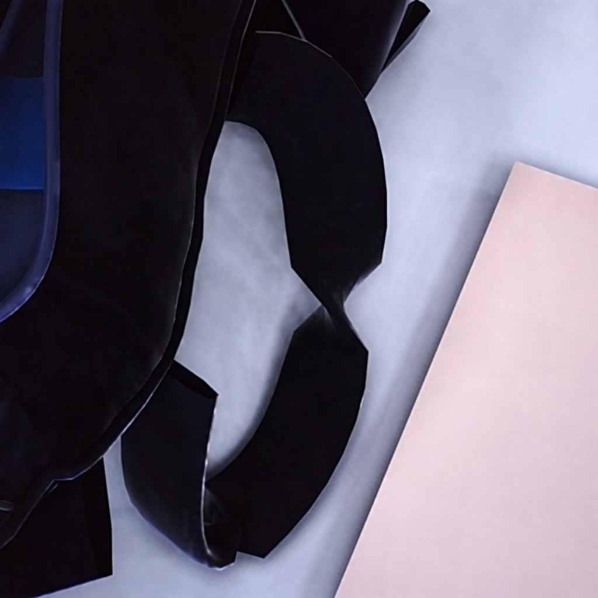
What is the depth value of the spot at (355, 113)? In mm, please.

approximately 267 mm

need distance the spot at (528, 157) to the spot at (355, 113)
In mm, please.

approximately 95 mm

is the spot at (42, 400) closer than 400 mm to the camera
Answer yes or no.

yes

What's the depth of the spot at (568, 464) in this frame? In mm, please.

approximately 273 mm

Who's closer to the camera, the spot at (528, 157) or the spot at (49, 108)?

the spot at (49, 108)

